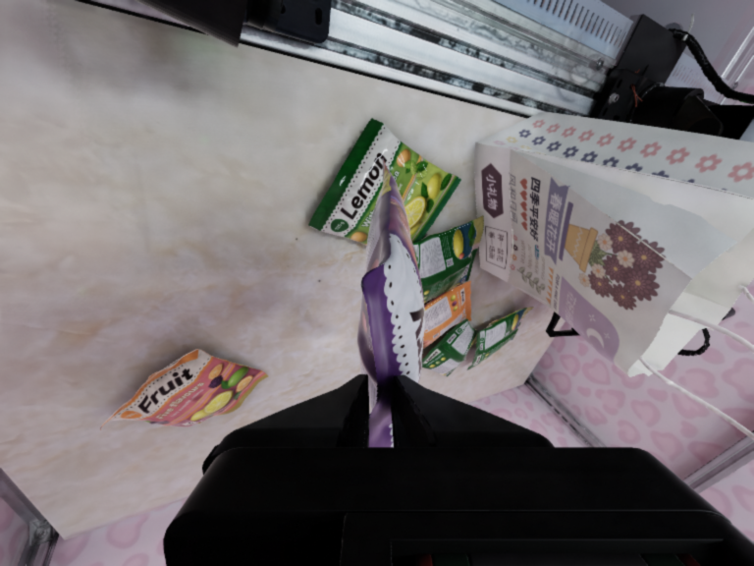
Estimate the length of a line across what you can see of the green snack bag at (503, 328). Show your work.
Real size: about 16.7 cm
Endpoints: (475, 350), (534, 306)
Size in pixels = sqrt((534 - 475)^2 + (350 - 306)^2) = 74 px
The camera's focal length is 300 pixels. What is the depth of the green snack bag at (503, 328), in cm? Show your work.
Distance from the camera = focal length * real size / size in pixels = 300 * 16.7 / 74 = 67.7 cm
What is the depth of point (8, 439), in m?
0.35
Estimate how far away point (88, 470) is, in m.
0.42
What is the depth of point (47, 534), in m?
0.48
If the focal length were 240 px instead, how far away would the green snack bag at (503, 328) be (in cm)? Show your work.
Distance from the camera = focal length * real size / size in pixels = 240 * 16.7 / 74 = 54.2 cm
